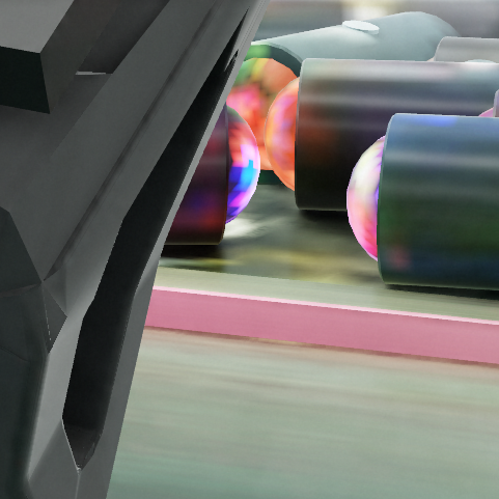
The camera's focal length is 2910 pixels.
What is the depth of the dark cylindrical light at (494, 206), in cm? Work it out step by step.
True size ≈ 4.4 cm
Opposite edges: (494, 290), (496, 117)
Apparent size = sqrt((496 - 494)^2 + (290 - 117)^2) = 173 px
Distance from the camera = focal length * true size / apparent size = 2910 * 4.4 / 173 = 74.0 cm
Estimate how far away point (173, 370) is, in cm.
67.4
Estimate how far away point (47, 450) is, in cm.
28.3
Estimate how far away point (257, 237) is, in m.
0.816
